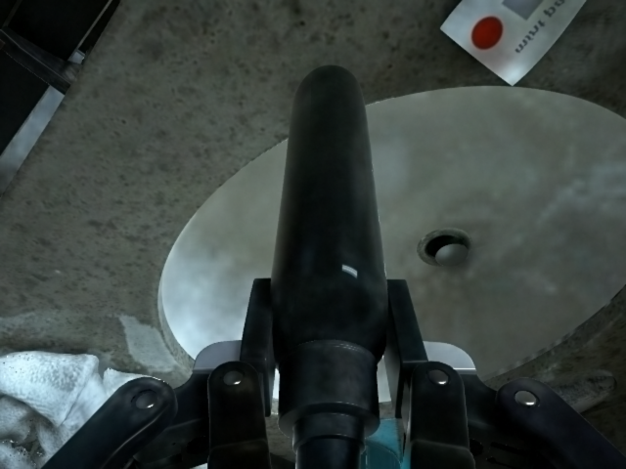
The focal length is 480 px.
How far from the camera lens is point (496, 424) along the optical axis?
0.353 ft

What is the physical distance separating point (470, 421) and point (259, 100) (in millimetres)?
204

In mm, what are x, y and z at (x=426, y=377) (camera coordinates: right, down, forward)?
(27, 33, 112)

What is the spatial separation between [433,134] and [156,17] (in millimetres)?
268

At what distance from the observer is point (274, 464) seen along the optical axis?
58.4 centimetres

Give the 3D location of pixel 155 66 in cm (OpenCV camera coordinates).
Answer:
(-8.2, -8.7, 25.1)

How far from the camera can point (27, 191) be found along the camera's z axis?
31.0cm

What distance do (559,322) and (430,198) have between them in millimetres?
169

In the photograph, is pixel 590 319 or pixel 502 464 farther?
pixel 590 319

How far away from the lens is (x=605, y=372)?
1.488ft

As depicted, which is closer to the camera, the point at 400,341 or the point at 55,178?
the point at 400,341

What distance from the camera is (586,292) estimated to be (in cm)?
43.4

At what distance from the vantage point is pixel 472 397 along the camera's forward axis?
4.50 inches

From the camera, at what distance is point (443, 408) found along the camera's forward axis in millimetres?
104

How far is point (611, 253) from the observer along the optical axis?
40.9 cm

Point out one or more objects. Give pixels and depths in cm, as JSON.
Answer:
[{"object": "basin stopper", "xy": [450, 252], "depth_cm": 54.3}, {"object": "black bottle", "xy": [343, 276], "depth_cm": 12.7}]

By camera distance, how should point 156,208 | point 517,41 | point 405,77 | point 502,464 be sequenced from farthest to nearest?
point 156,208 > point 405,77 > point 517,41 > point 502,464

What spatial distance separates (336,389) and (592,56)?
0.224 meters
